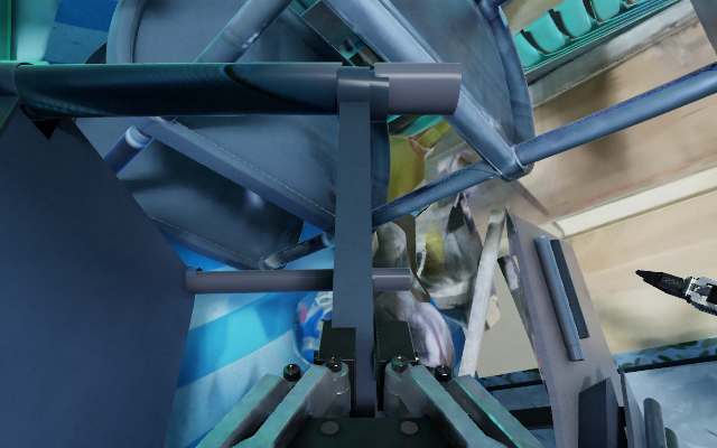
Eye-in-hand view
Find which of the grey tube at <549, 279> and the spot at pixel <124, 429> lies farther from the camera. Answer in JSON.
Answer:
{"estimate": "grey tube at <549, 279>"}
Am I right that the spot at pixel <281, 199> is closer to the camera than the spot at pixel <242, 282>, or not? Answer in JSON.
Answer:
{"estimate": false}
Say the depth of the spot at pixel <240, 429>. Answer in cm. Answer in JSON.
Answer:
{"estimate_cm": 9.9}
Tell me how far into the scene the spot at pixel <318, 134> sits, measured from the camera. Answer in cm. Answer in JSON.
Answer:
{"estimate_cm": 64.1}
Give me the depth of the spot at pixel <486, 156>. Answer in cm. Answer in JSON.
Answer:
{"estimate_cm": 44.4}
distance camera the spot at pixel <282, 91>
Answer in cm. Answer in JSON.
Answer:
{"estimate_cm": 22.3}
